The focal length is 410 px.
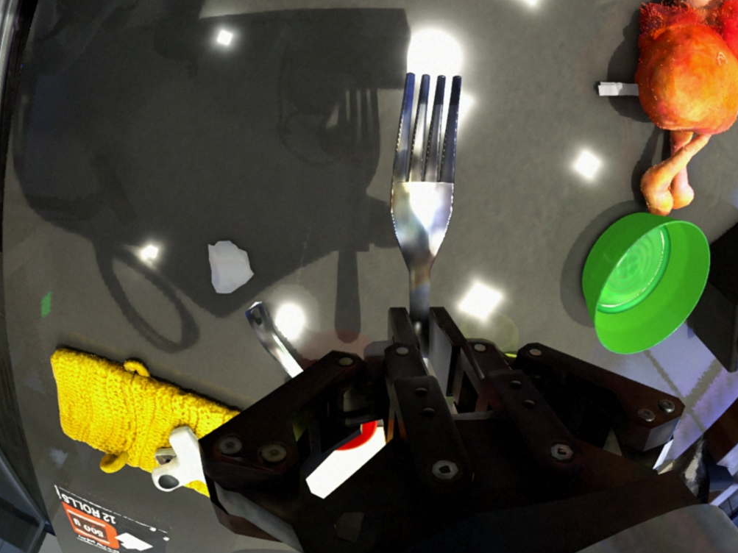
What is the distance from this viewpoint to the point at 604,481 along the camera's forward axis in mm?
69

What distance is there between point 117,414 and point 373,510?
387 mm

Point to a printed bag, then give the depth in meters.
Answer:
(141, 549), 0.585 meters

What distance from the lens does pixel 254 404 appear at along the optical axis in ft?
0.314

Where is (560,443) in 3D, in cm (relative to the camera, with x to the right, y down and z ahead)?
(4.1, 3.6, 7.5)

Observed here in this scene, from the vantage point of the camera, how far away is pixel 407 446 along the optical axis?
0.266 ft

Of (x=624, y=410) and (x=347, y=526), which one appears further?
(x=624, y=410)

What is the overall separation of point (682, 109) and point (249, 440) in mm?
264

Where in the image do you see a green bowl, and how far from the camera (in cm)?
[664,264], 29.6 cm

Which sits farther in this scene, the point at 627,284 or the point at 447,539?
the point at 627,284

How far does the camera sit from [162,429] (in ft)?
1.162

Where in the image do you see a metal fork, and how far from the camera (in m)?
[425, 221], 0.162 m

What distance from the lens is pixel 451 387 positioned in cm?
14.1

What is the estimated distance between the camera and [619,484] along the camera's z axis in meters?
0.068

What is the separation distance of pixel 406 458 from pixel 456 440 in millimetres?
11

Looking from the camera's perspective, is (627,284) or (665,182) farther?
(627,284)

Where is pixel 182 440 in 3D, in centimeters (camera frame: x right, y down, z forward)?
(-17.5, 16.0, 33.9)

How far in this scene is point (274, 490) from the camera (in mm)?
78

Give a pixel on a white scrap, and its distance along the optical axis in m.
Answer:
(230,270), 0.285 m

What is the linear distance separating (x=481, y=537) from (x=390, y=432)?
68 millimetres

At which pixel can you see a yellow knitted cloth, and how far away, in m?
(119, 405), 0.336 m

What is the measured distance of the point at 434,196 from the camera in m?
0.159
